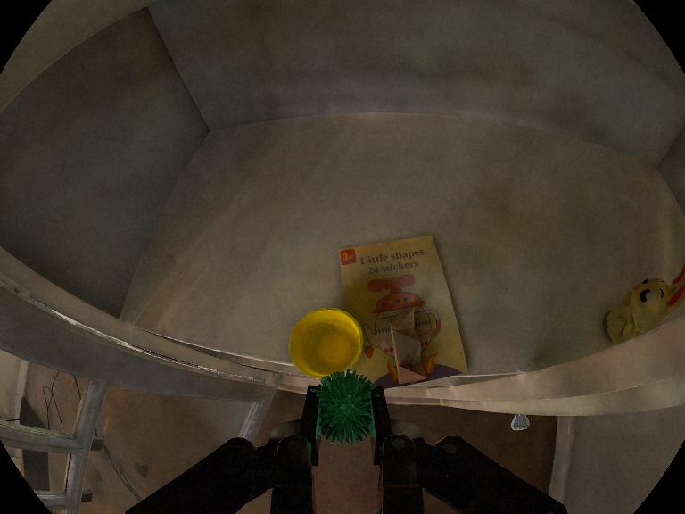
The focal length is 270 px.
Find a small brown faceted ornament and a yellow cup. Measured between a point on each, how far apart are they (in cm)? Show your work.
Small brown faceted ornament: at (409, 370), depth: about 19.7 cm
Yellow cup: at (328, 332), depth: about 24.1 cm
Gap in the image plane: about 7.0 cm
Depth gap = 24.1 - 19.7 = 4.4 cm
Straight-line distance = sqrt(gap in the image plane^2 + depth gap^2) = sqrt(7.0^2 + 4.4^2) = 8.3 cm
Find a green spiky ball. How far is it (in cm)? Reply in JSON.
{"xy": [337, 403], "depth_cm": 10.8}
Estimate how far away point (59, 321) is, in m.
0.166
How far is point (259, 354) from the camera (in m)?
0.243
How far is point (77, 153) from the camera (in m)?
0.195
